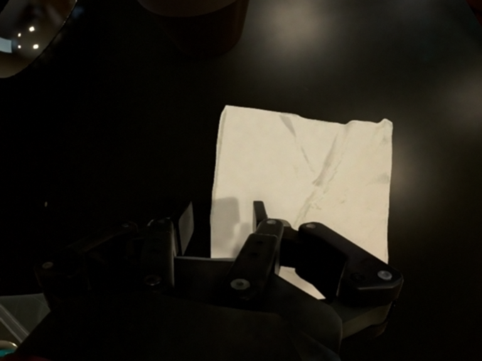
> remaining gripper advance to pixel (106, 144)?
It's 3.2 cm.
> How far forward until the jaws are level with pixel (391, 82)?
Around 4.4 cm to go.
> my fingertips and pixel (218, 71), less than 20 cm apart? Return a boolean.
true
> How much do the fingers need to go left or right to get in line with pixel (106, 144)?
Approximately 10.2 cm left.
> Does reaching pixel (391, 82) mean moving the hand left or right?
Right, as far as I can tell.
